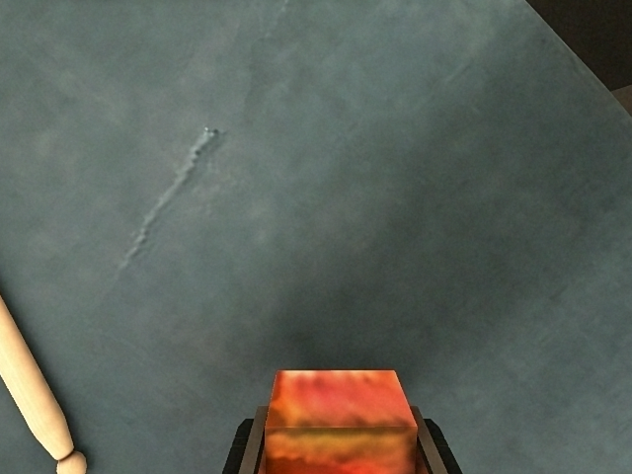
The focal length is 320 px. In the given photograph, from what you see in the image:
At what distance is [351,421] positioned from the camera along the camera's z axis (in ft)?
0.395

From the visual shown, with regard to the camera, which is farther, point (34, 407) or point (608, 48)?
point (608, 48)

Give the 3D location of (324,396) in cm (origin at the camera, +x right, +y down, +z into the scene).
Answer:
(0.4, 6.8, 13.5)

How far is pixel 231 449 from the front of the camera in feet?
0.400

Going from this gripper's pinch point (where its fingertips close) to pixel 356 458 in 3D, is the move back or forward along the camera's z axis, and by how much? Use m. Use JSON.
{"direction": "back", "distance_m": 0.023}

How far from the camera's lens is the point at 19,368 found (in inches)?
7.05

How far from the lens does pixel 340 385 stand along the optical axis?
0.465 ft

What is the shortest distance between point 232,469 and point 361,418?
0.050 meters

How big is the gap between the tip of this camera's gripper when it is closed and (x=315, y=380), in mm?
22

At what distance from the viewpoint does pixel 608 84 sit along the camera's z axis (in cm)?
28.5

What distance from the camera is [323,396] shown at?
0.442 feet

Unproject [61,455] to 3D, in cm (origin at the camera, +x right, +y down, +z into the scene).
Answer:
(-14.9, 12.8, 18.8)

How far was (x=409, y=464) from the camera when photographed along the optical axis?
0.120 m

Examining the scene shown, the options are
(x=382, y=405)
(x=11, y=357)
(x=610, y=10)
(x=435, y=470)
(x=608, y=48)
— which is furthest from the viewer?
(x=608, y=48)

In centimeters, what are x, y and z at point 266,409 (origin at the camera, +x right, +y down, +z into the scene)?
(-2.1, 7.5, 13.8)

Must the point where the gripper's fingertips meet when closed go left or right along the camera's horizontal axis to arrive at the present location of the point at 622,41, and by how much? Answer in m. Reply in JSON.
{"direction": "right", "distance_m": 0.237}

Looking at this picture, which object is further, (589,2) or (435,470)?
(589,2)

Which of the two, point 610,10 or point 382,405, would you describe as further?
point 610,10

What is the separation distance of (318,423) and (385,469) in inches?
1.23

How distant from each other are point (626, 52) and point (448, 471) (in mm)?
343

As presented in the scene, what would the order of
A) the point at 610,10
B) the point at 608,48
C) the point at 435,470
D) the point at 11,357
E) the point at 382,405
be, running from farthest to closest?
the point at 608,48 → the point at 610,10 → the point at 11,357 → the point at 382,405 → the point at 435,470

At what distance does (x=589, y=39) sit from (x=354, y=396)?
0.351 metres

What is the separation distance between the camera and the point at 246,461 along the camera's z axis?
112mm

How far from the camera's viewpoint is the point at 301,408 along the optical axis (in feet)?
0.420

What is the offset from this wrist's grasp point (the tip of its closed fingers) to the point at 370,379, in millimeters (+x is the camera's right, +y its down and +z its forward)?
(16, -20, 4)

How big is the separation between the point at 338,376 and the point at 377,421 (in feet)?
0.102
